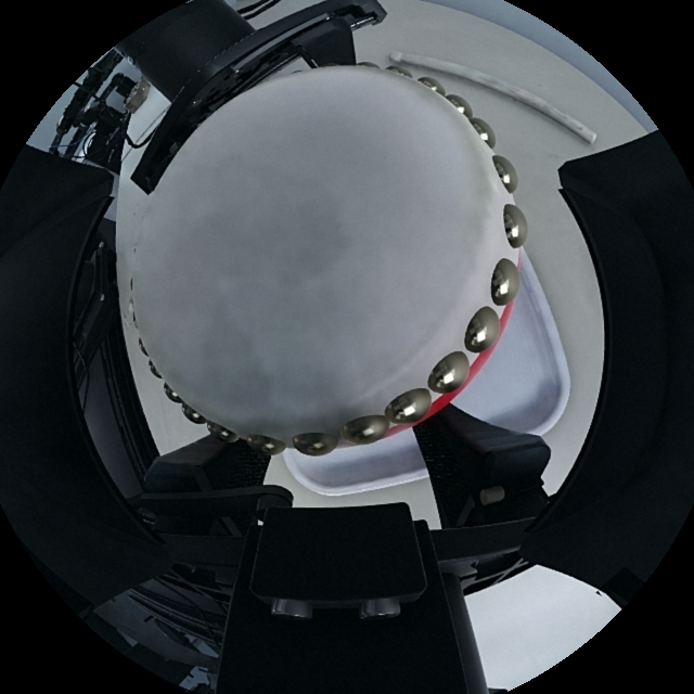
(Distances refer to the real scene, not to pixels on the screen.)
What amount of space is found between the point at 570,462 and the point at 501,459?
0.465 ft

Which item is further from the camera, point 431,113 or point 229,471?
point 229,471

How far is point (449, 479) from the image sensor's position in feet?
0.261

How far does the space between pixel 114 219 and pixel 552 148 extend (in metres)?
1.341

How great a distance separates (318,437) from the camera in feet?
0.162

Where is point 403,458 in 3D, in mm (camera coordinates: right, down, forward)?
(36, 70, 152)

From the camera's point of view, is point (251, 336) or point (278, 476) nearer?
point (251, 336)

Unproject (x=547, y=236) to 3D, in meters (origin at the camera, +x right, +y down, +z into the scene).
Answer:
(0.137, -0.075, 0.131)

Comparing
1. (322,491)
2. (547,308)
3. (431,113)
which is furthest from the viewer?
(322,491)

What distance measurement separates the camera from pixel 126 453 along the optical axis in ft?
0.894

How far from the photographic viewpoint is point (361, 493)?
0.165 meters

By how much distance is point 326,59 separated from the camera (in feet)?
0.198

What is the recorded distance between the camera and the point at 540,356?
0.422 ft

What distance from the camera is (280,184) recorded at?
0.156ft

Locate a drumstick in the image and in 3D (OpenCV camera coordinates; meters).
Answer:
[444,68], at (0.096, -0.275, 0.140)

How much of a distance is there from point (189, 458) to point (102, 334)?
423 millimetres

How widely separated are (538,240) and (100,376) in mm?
582

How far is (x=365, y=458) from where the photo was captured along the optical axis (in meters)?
0.162

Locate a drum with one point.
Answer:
(256,317)
